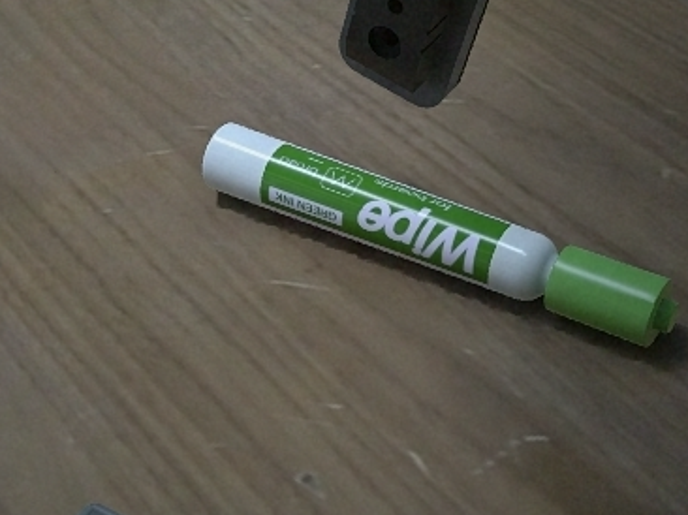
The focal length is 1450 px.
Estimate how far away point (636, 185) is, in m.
0.379
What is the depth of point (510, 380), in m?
0.326
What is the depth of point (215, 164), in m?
0.374
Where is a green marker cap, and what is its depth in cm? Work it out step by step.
Pixel: (632, 294)
Endpoints: (549, 275), (676, 319)
Apparent span = sqrt((676 - 549)^2 + (319 - 275)^2) = 134 px
Physical span ≈ 3.0 cm
Depth = focal length * physical span / apparent span = 1450 * 3.0 / 134 = 32.5 cm
